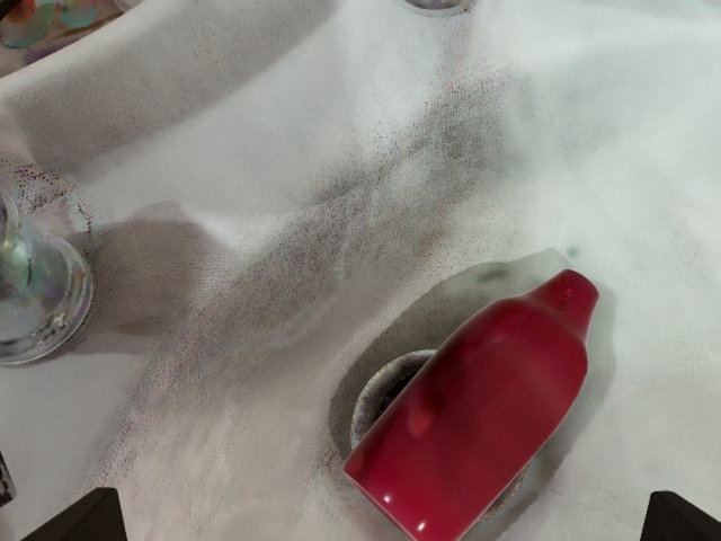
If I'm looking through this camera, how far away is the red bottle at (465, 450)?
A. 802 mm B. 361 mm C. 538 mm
B

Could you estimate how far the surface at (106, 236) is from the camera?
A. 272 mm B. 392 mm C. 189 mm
A

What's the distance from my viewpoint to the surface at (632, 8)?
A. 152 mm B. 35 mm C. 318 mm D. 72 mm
C

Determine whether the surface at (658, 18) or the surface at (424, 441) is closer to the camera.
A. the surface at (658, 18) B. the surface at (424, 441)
A

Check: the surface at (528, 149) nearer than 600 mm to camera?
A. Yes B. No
A

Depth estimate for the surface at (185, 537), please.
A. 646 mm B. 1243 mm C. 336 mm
C

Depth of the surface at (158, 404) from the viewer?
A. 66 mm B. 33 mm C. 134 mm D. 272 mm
D

